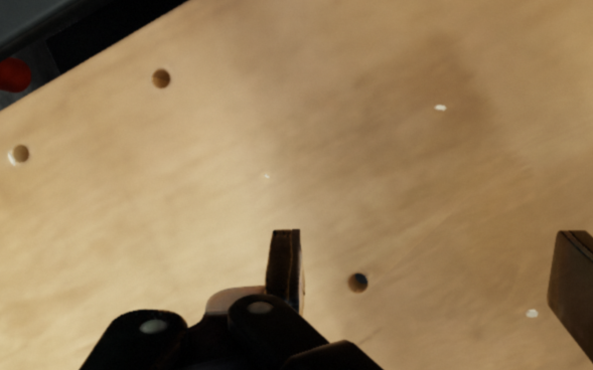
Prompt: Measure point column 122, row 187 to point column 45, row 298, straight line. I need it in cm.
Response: 6.9 cm

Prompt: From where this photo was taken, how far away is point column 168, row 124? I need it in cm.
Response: 29.9 cm

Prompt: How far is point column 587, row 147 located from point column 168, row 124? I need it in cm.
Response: 18.8 cm

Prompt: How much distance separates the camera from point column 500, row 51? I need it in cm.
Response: 27.4 cm

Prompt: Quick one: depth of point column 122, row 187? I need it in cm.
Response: 30.3 cm

